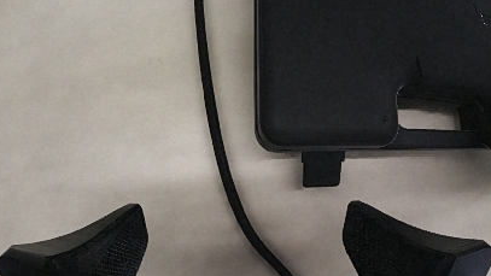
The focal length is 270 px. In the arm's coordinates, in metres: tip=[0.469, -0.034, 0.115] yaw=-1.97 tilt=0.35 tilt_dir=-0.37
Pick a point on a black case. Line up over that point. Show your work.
Black case: at (392, 30)
Going straight down, the gripper lands at: (245, 205)
Gap right in the picture ≈ 0.093 m
Gap up in the picture ≈ 0.110 m
Picture right, in the arm's axes = (cos(yaw), sin(yaw)) = (cos(-1.97), sin(-1.97)) = (-0.389, -0.921)
Picture up, in the arm's axes = (-sin(yaw), cos(yaw)) = (0.921, -0.389)
Move = gap right × picture right + gap up × picture up = 0.093 × (-0.389, -0.921) + 0.110 × (0.921, -0.389) = (0.065, -0.128) m
Target = tip + move = (0.469, -0.034) + (0.065, -0.128) = (0.534, -0.162) m
Length of the move = √(0.065² + (-0.128)²) = 0.144 m
Already lined up (within 0.02 m)? 0.144 ≥ 0.02, so no
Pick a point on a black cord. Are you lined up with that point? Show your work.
Black cord: at (267, 256)
Going straight down, the gripper lands at: (245, 205)
Gap right in the picture ≈ 0.014 m
Gap up in the picture ≈ -0.036 m
Picture right, in the arm's axes = (cos(yaw), sin(yaw)) = (cos(-1.97), sin(-1.97)) = (-0.389, -0.921)
Picture up, in the arm's axes = (-sin(yaw), cos(yaw)) = (0.921, -0.389)
Move = gap right × picture right + gap up × picture up = 0.014 × (-0.389, -0.921) + (-0.036) × (0.921, -0.389) = (-0.039, 0.001) m
Target = tip + move = (0.469, -0.034) + (-0.039, 0.001) = (0.430, -0.033) m
Length of the move = √((-0.039)² + 0.001²) = 0.039 m
Lined up (within 0.02 m)? 0.039 ≥ 0.02, so no
